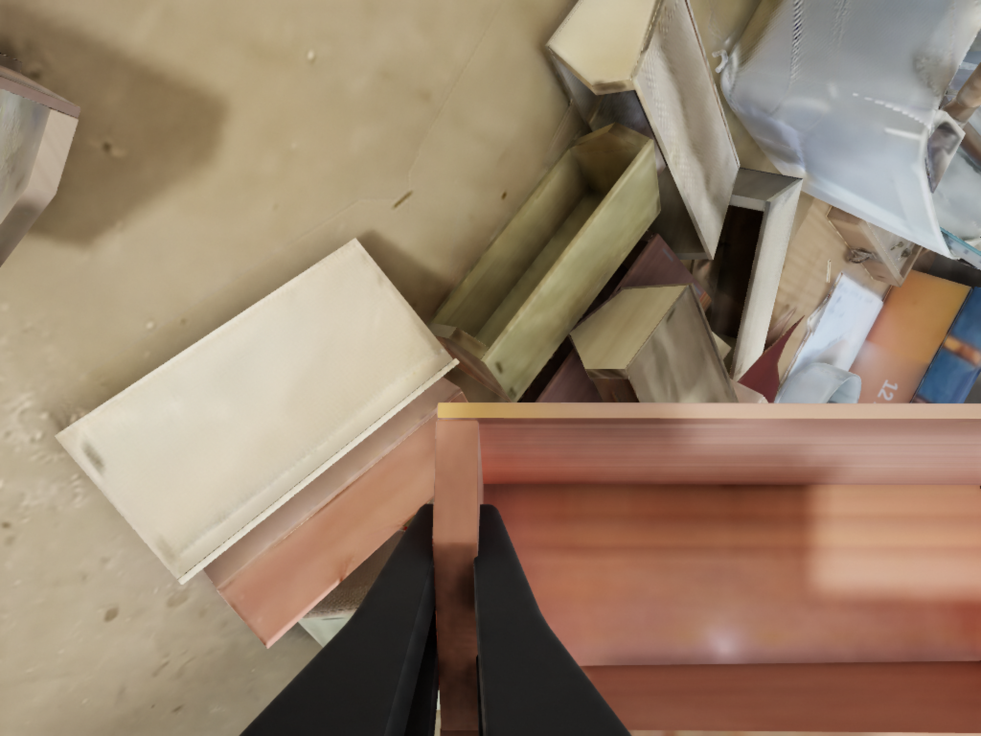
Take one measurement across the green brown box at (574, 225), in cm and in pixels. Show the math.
Physical span ≈ 12.7 cm
Edge pixels: (464, 371), (643, 135)
Span in pixels = √((643 - 464)² + (371 - 135)²) = 296 px
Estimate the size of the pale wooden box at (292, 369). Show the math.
Physical span ≈ 12.1 cm
Edge pixels: (117, 510), (395, 287)
Span in pixels = √((395 - 117)² + (510 - 287)²) = 356 px
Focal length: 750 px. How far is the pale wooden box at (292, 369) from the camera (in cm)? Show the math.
Depth = focal length × physical span / span in pixels = 750 × 12.1 / 356 = 25.5 cm
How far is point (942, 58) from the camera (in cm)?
34.1
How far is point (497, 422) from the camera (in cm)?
10.9
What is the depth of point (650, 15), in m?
0.302
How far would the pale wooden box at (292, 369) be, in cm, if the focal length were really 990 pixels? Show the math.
Depth = focal length × physical span / span in pixels = 990 × 12.1 / 356 = 33.6 cm
